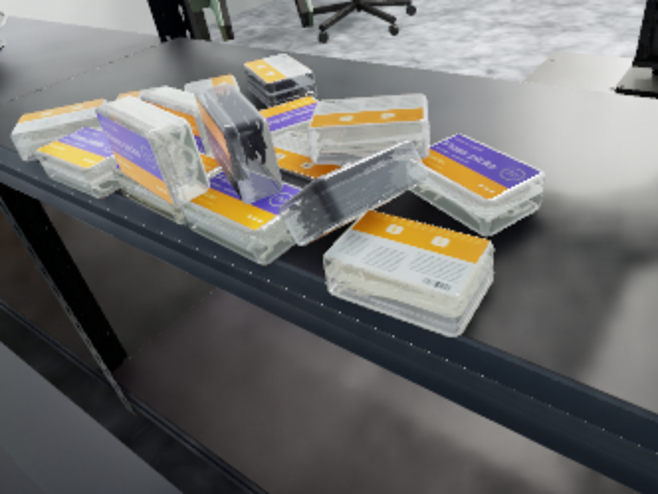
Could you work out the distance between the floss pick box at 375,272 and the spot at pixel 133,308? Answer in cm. roughly 91.3 centimeters
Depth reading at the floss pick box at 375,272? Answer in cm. roughly 28.1 centimeters
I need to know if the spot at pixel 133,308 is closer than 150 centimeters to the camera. yep
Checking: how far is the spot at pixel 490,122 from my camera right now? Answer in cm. roughly 46.8 centimeters
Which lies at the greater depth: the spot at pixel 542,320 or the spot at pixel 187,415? the spot at pixel 187,415
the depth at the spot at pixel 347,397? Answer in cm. roughly 82.5 centimeters
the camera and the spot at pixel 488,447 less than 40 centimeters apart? nope
